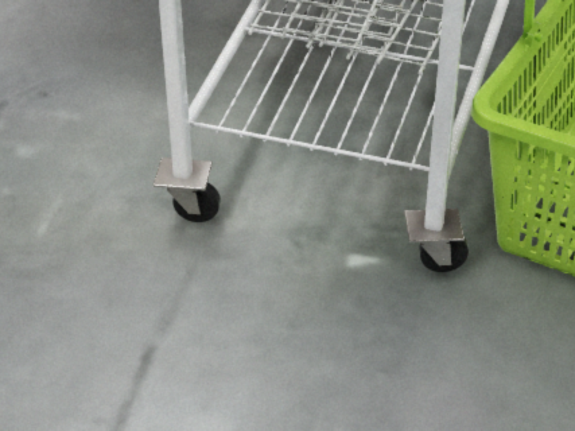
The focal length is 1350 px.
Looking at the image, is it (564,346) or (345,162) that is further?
(345,162)

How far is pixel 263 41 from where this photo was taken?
1564mm

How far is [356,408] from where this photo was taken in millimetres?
1166

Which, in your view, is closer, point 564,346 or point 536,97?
point 564,346

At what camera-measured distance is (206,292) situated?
1.269 meters

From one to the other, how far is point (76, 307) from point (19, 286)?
0.064 metres

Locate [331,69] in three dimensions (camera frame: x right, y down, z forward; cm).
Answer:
(5.0, -16.5, 152.3)

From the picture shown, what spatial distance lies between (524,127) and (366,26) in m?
0.286

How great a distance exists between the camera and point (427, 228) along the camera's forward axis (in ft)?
4.086

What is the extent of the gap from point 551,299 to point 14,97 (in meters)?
0.631

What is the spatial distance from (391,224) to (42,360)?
0.368 meters

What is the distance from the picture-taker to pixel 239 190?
137.4 centimetres

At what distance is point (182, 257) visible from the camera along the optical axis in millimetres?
1303

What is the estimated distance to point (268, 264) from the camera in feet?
4.252

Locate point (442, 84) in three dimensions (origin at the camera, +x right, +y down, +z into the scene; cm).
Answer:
(13.0, -11.0, 113.2)

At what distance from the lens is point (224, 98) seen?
1.485 metres

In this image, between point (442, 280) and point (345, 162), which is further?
point (345, 162)
